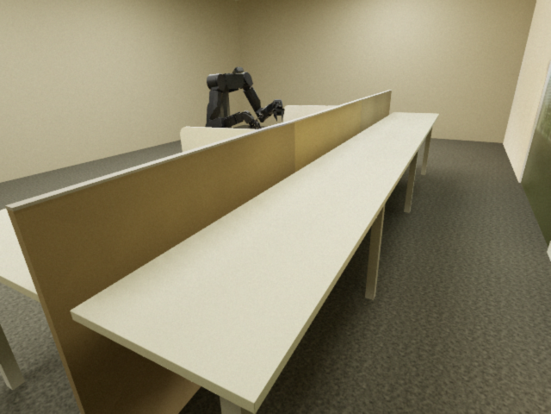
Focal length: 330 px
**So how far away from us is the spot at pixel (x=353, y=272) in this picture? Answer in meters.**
2.21 meters.

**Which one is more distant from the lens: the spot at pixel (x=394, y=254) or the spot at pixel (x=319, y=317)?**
The spot at pixel (x=394, y=254).

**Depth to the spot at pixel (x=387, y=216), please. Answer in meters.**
3.04 meters.

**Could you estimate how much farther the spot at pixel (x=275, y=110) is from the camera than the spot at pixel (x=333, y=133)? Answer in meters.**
0.42 meters.

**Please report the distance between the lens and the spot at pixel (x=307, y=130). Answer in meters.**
2.01 meters.

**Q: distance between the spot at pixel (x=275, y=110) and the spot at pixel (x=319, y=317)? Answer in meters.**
1.80 meters.

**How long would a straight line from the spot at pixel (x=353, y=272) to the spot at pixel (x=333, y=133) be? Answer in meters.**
1.01 meters.

